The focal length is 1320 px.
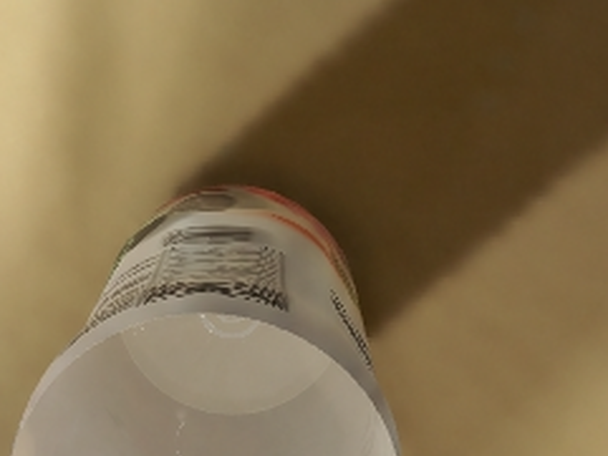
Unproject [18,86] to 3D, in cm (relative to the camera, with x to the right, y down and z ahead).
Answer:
(-7.8, -3.8, 35.7)

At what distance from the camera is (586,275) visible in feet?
1.212

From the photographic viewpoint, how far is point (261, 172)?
36.2cm

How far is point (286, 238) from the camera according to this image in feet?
0.963

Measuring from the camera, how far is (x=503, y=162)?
363mm

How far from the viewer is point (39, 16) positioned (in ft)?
1.160

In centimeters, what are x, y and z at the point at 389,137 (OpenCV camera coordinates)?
(2.3, -2.5, 36.2)

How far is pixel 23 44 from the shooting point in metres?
0.355

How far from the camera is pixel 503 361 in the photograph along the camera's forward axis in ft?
1.224

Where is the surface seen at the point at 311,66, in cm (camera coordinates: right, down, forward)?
(0.2, -4.4, 35.8)

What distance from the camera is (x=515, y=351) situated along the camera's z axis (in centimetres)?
37.3

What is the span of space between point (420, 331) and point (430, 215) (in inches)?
1.29

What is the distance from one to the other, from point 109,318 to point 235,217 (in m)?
0.089

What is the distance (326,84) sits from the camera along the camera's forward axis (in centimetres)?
35.9
